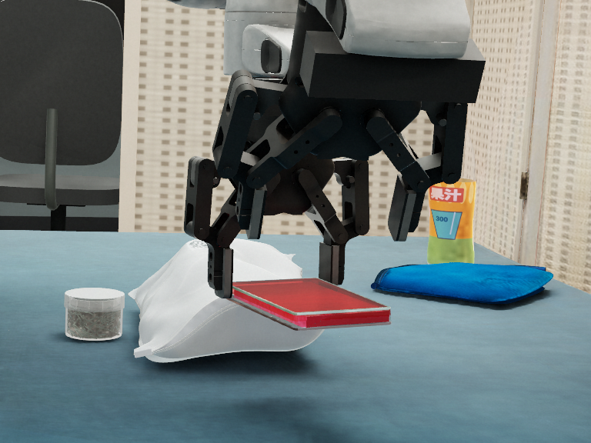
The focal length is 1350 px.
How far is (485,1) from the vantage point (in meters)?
2.124

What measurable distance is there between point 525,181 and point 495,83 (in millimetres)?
273

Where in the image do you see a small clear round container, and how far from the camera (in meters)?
(111, 330), 1.210 meters

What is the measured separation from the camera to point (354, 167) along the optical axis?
102.8 centimetres

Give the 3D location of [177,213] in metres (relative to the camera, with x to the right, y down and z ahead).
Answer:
(-0.199, -0.014, 2.277)

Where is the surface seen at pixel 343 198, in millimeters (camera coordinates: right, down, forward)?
(37, -18, 1051)

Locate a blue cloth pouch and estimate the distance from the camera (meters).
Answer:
(485, 290), 1.469 meters

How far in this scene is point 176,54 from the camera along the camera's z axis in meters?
2.243

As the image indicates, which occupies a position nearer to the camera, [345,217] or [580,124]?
[345,217]

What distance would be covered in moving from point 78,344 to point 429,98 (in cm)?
58.3

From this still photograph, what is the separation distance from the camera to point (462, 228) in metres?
1.669

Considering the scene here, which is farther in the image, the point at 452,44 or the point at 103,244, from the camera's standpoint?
the point at 103,244

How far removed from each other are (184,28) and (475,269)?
2.840 feet

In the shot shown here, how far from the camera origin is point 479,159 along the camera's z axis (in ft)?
6.931

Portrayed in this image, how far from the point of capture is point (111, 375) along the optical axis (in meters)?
1.087

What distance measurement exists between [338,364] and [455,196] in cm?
54.4

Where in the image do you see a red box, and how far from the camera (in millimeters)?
(321, 324), 921 millimeters

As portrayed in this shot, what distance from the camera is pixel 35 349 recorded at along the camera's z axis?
1.165 m

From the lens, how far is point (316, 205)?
1.014 m

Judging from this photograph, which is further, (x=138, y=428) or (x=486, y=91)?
(x=486, y=91)
